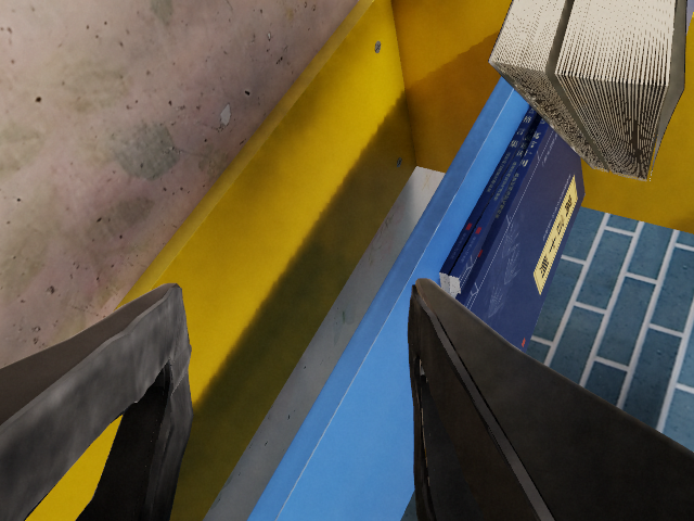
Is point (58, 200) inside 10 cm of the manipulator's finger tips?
No
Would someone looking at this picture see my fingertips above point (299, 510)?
Yes
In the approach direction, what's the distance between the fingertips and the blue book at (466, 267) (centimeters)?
22.7 cm
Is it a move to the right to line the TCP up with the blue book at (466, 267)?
Yes
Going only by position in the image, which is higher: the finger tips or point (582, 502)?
The finger tips
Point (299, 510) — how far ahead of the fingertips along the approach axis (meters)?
0.101 m
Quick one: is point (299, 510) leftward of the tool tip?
Yes
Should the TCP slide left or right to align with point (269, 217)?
Left
